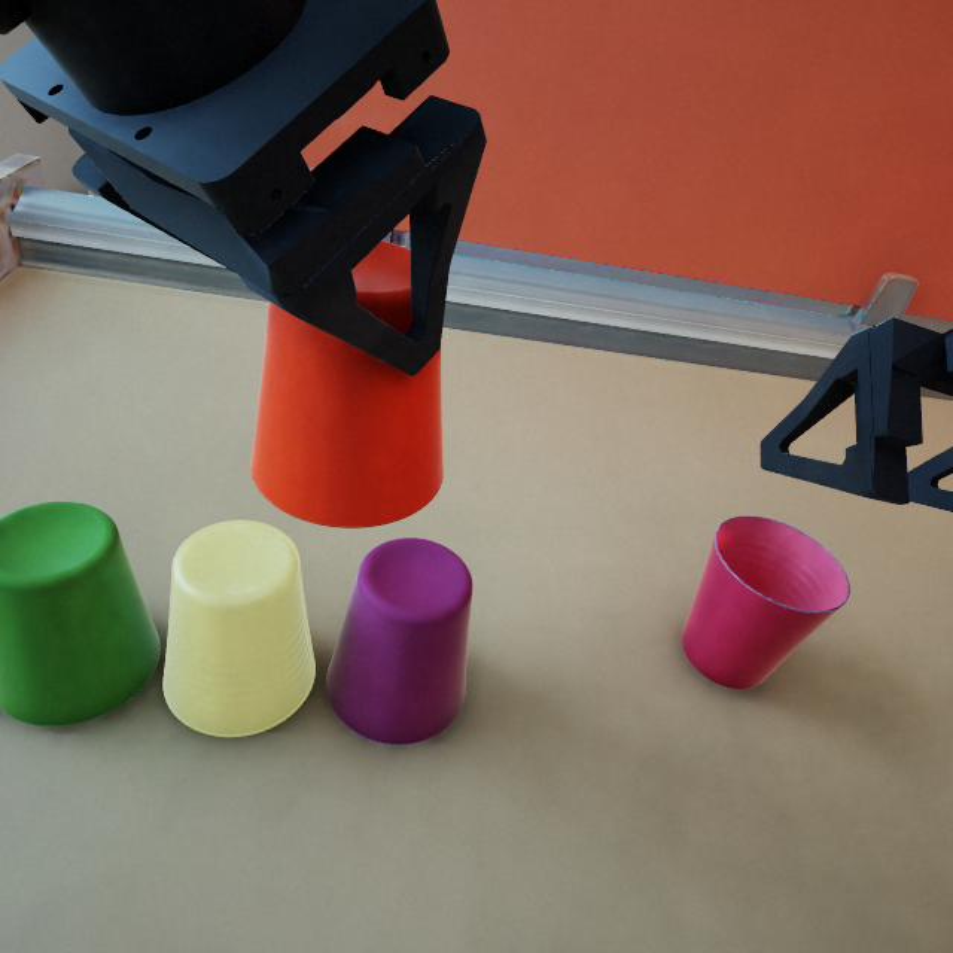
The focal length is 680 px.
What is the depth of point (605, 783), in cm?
35.2
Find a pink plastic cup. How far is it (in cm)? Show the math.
Location: (776, 596)
Edges: (688, 658), (809, 536)
Size in the image = sqrt((809 - 688)**2 + (658 - 536)**2) = 172 px
Actual size ~ 10.4 cm
Depth = focal length * actual size / size in the image = 680 * 10.4 / 172 = 41.1 cm
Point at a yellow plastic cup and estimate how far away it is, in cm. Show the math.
Location: (252, 654)
Edges: (238, 520), (238, 737)
Size in the image = 737 - 520 = 217 px
Actual size ~ 10.6 cm
Depth = focal length * actual size / size in the image = 680 * 10.6 / 217 = 33.2 cm
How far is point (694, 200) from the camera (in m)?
0.732
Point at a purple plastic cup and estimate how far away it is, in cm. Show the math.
Location: (380, 678)
Edges: (391, 744), (406, 537)
Size in the image = sqrt((406 - 391)**2 + (744 - 537)**2) = 208 px
Actual size ~ 10.4 cm
Depth = focal length * actual size / size in the image = 680 * 10.4 / 208 = 34.0 cm
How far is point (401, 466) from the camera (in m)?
0.244
